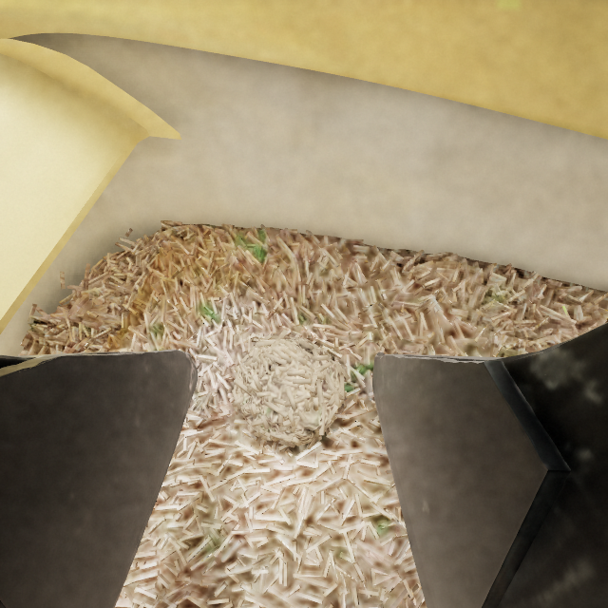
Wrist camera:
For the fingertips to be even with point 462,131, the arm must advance 2 centimeters.
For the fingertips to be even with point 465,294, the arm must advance 2 centimeters.
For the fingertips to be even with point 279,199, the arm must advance 5 centimeters.
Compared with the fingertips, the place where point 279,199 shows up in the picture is higher.
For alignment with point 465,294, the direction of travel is right.
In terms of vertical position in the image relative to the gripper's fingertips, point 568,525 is further down.
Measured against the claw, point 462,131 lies right.
